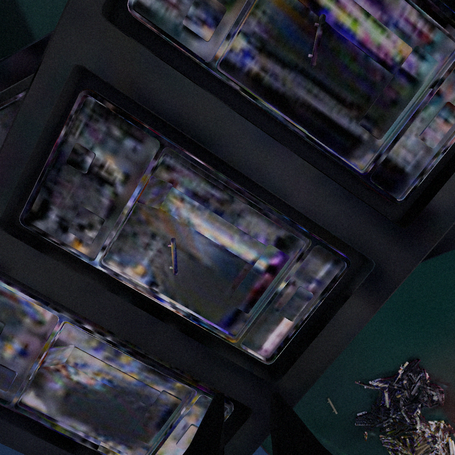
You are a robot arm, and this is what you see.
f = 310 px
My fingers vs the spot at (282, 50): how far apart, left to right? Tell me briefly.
Something like 1.7cm to the right.

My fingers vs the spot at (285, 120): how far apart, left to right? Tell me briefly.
Something like 1.8cm to the right.

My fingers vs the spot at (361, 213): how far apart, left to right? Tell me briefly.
Something like 5.6cm to the right.

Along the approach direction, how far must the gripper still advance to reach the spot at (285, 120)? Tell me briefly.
Roughly 5.3cm ahead of the tips.

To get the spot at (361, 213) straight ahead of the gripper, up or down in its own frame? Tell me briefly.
The gripper should go up.

